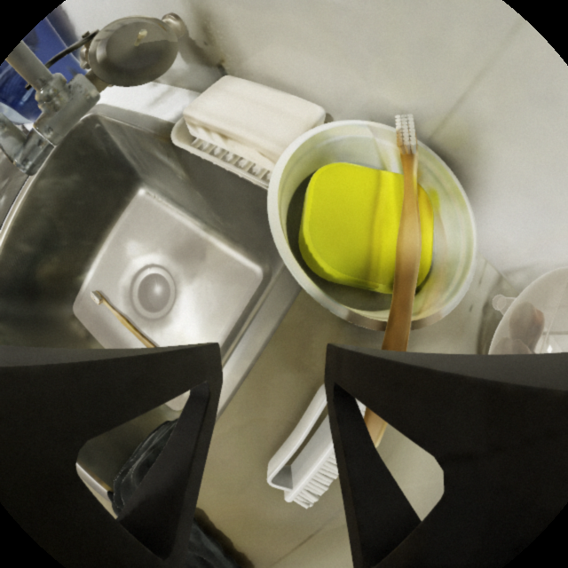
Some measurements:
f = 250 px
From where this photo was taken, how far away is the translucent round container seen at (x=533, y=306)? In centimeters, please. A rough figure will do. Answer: 10 cm
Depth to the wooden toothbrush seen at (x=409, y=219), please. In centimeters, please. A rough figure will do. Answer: 11 cm
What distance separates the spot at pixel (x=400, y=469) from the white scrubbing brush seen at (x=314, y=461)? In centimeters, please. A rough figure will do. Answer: 10 cm
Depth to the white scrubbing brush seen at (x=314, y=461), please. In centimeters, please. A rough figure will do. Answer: 13 cm
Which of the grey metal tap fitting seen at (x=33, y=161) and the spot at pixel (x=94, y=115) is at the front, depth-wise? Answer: the grey metal tap fitting seen at (x=33, y=161)
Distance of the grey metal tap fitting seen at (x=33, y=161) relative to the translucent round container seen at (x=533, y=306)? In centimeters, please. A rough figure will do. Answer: 35 cm
